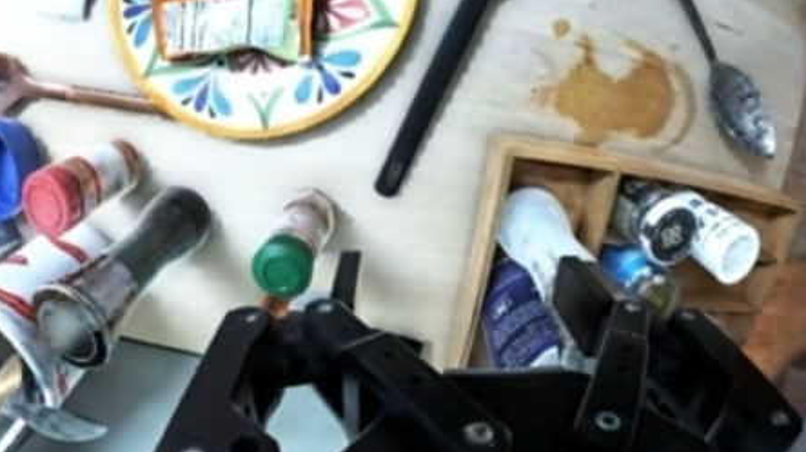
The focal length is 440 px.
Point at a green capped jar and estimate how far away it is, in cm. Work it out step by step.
Position in the image: (311, 209)
Edges: (279, 212), (328, 234)
Apparent span = sqrt((328 - 279)**2 + (234 - 212)**2) = 54 px
True span ~ 4.3 cm
Distance = focal length * true span / apparent span = 440 * 4.3 / 54 = 35.0 cm
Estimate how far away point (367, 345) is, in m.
0.093
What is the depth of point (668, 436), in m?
0.071
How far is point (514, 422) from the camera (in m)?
0.080
